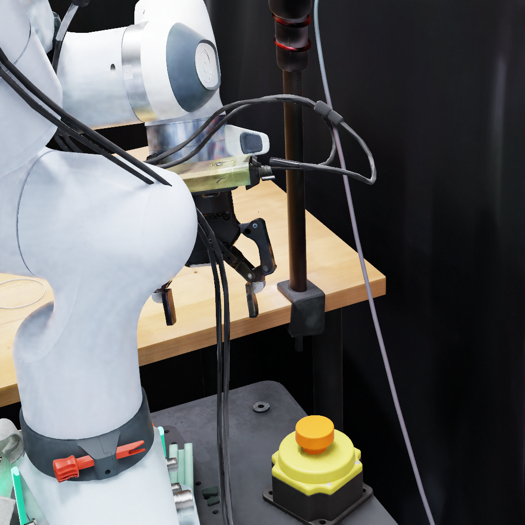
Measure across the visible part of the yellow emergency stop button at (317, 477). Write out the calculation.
Physical size ~ 10.3 cm
Endpoints: (279, 445), (356, 509)
Size in pixels = sqrt((356 - 279)**2 + (509 - 445)**2) = 100 px
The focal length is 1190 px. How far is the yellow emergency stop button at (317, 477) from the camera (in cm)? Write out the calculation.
Distance = focal length * physical size / size in pixels = 1190 * 10.3 / 100 = 122.6 cm
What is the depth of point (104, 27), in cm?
220.6
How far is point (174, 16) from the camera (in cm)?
117.8
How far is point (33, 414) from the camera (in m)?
1.06
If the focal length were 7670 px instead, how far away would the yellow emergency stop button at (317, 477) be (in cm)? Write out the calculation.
Distance = focal length * physical size / size in pixels = 7670 * 10.3 / 100 = 790.0 cm
